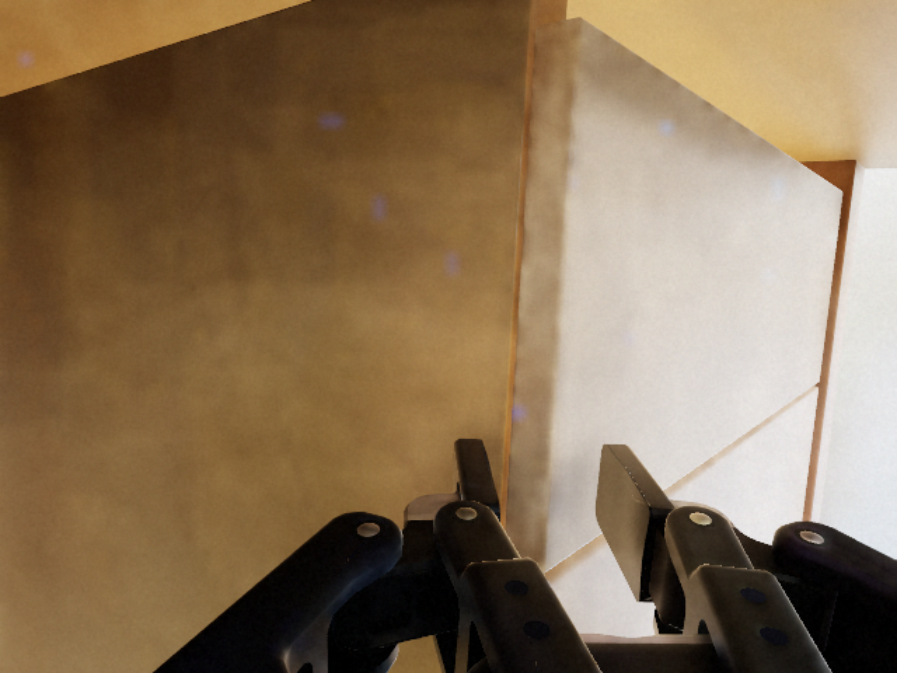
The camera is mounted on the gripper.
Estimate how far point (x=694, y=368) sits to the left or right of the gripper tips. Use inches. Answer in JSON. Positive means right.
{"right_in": 2.8}

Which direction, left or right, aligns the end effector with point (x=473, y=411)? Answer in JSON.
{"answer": "left"}

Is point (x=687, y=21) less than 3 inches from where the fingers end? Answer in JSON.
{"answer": false}

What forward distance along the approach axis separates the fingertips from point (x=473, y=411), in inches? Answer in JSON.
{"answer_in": 0.5}

